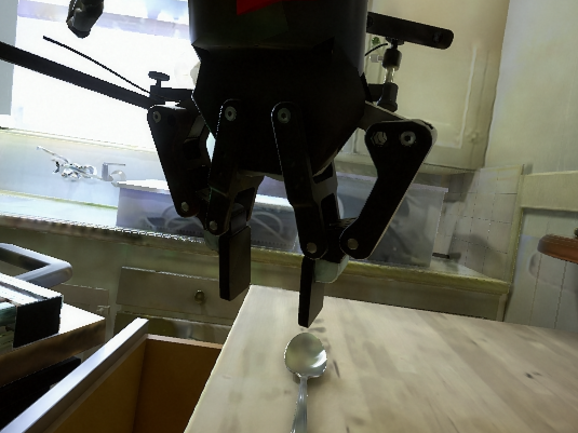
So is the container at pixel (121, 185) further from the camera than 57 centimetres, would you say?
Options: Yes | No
Yes
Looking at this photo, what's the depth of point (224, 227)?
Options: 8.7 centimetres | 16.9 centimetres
16.9 centimetres
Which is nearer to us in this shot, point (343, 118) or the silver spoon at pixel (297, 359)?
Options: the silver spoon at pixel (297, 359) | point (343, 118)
point (343, 118)
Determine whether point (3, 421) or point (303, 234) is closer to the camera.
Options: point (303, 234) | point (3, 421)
point (303, 234)
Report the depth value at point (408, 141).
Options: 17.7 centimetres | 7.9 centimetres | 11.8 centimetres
11.8 centimetres
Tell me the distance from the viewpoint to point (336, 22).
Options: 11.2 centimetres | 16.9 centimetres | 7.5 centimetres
11.2 centimetres
